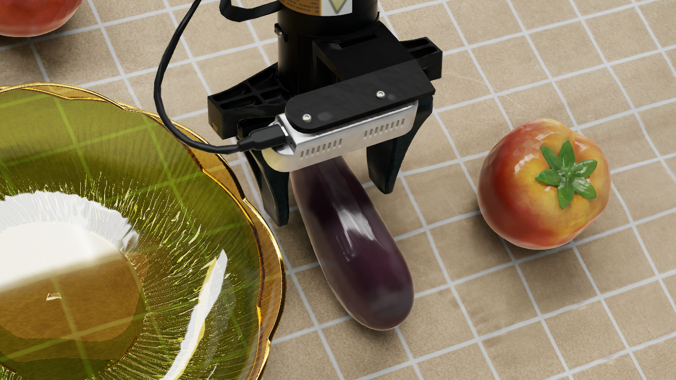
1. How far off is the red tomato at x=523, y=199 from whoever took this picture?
1.132 m
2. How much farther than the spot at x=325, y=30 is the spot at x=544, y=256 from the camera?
0.155 m
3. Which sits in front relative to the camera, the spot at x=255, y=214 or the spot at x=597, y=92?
the spot at x=255, y=214
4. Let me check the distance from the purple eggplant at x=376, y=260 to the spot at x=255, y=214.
0.078 m
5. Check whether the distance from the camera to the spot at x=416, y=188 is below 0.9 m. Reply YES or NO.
NO
